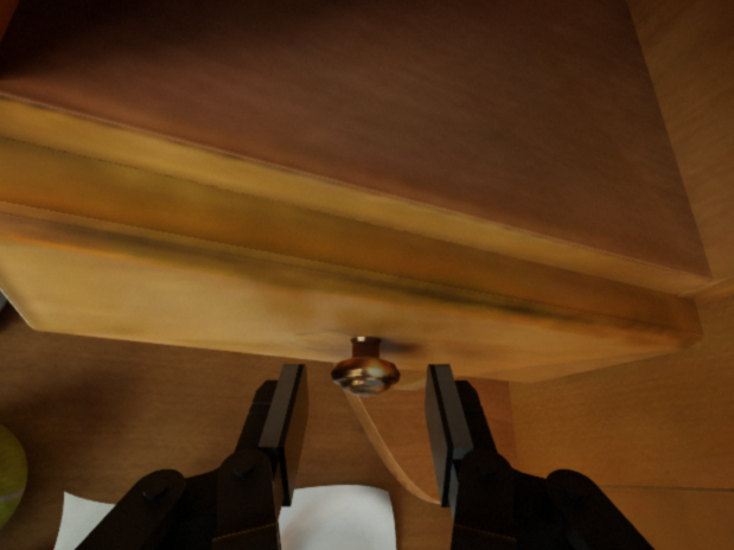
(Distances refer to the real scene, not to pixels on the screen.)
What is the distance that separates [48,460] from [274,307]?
0.228 meters

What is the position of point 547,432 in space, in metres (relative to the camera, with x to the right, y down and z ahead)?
(0.134, 0.117, 0.340)

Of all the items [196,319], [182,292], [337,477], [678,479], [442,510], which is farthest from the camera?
[442,510]

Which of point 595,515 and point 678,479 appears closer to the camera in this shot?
point 595,515

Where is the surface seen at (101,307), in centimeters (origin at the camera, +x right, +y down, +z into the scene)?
(-7.1, 0.9, 12.3)

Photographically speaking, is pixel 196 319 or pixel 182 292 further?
pixel 196 319

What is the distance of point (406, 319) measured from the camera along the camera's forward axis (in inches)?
5.08

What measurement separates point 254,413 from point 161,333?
42 millimetres

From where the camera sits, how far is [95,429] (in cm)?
27.3

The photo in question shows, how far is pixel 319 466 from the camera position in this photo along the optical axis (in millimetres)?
317

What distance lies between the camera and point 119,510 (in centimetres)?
9.8

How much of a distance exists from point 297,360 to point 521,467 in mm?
195

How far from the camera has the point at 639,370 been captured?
0.926ft

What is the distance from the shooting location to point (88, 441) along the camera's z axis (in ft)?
0.883

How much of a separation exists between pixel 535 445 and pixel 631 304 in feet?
0.784

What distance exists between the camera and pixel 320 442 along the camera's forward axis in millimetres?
323

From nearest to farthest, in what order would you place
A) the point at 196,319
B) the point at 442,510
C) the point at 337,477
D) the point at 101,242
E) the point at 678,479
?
the point at 101,242
the point at 196,319
the point at 678,479
the point at 337,477
the point at 442,510

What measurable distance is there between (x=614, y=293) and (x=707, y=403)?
6.16 inches

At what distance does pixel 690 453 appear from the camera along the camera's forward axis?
0.811 feet

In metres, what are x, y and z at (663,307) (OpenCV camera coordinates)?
(0.099, 0.011, 0.153)

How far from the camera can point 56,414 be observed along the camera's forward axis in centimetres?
26.8

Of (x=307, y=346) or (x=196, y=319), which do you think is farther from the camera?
(x=307, y=346)

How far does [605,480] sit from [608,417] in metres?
0.039
